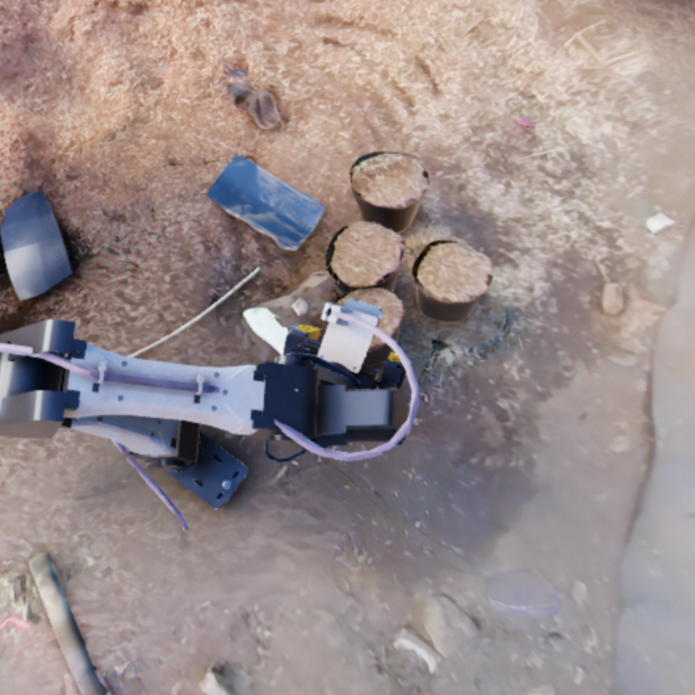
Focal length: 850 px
What depth would a depth sensor at the camera report for the flat blue rectangle located at (241, 189)? Reply in plain English.
The flat blue rectangle located at (241, 189) sits about 1.29 metres away.
Report the depth value at the crumpled plastic scrap located at (238, 87). Reply in plain English.
Around 1.30 metres.
Distance from the crumpled plastic scrap located at (238, 87) to the flat blue rectangle located at (241, 189)? Reply in plain English.
Somewhere around 0.16 metres.
So how far away from us is the blue curved sheet located at (30, 273) in this picture? Reply in plain English.
1.25 metres from the camera.
quick q: the surface at (589, 548) under 0.7 metres from the cam? True or false?
False.
